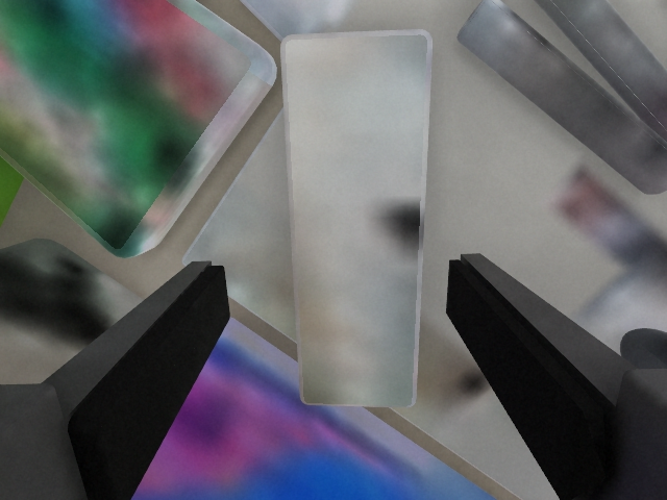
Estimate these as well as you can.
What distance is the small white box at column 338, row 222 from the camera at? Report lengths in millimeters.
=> 102 mm
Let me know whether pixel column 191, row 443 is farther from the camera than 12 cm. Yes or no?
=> no
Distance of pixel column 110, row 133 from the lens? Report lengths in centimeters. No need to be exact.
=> 10 cm
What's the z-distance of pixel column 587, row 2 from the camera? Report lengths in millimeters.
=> 88 mm
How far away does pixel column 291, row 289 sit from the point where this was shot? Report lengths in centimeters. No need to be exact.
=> 12 cm
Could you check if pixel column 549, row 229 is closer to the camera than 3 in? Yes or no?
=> no
